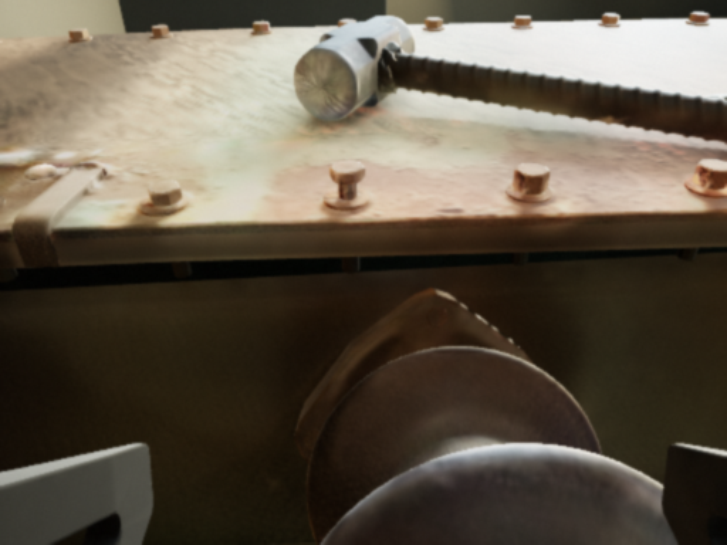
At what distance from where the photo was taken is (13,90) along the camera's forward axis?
472 mm

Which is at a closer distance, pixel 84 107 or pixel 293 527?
pixel 293 527

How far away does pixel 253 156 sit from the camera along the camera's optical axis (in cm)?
34.5

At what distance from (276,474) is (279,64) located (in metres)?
0.340

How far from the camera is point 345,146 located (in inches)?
13.97

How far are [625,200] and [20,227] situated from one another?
0.956ft

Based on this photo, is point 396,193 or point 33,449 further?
point 33,449

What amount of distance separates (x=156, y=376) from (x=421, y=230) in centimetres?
18.4

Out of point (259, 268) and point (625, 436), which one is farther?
point (625, 436)

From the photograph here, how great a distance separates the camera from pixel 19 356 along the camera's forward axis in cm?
35.0

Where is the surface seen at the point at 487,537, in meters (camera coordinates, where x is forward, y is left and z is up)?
(0.146, -0.031, -0.065)

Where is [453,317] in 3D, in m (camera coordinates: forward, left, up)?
(0.319, -0.049, -0.024)

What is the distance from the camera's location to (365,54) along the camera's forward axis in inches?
15.06

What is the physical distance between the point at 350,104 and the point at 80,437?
0.867ft

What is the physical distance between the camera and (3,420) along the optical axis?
358 mm

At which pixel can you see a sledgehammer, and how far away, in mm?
(368, 74), 383 mm

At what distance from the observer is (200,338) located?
349mm

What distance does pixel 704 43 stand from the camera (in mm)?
556
